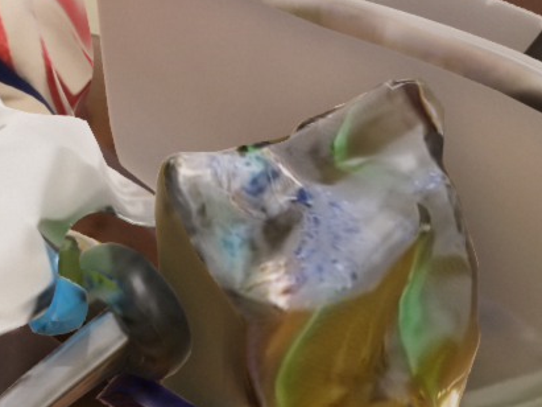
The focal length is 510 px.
**Question:** The spot at [373, 75] farther than the spot at [385, 177] by?
[A] 1.4 in
[B] 0.3 in
[C] 2.8 in
[D] 0.7 in
**Answer:** [A] 1.4 in

**Question:** Can you see whether the grey toy at [131, 303] or the spot at [245, 35] is farther from the camera?
[A] the spot at [245, 35]
[B] the grey toy at [131, 303]
**Answer:** [A] the spot at [245, 35]

**Question:** Estimate depth: the spot at [118, 394].
[A] 5.9 in
[B] 3.1 in
**Answer:** [A] 5.9 in

**Question:** Okay, the spot at [90, 402] versus the spot at [125, 333]: which one's closer to the camera?
[A] the spot at [90, 402]
[B] the spot at [125, 333]
**Answer:** [B] the spot at [125, 333]

**Question:** Where along the depth axis is the spot at [162, 325], counting from the camera?
[A] 5.3 in
[B] 11.5 in
**Answer:** [A] 5.3 in

